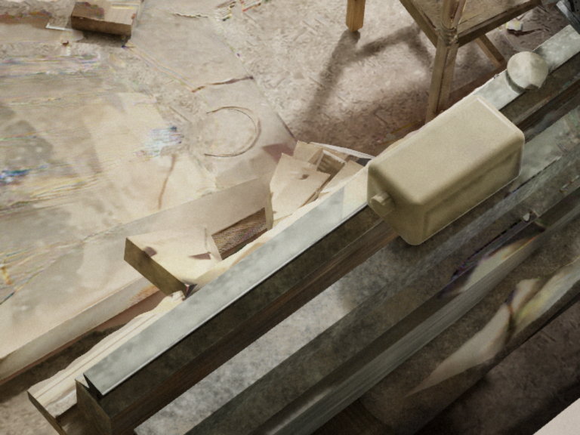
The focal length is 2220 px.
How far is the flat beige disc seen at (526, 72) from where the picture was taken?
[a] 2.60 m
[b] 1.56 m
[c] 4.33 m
c
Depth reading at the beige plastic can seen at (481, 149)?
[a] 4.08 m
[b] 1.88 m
a
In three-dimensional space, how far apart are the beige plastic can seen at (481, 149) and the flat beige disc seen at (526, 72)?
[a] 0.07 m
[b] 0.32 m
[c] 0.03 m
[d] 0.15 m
b
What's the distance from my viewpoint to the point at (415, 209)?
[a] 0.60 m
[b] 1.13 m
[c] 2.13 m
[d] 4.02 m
d
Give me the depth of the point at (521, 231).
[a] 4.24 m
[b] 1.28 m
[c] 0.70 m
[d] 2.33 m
a
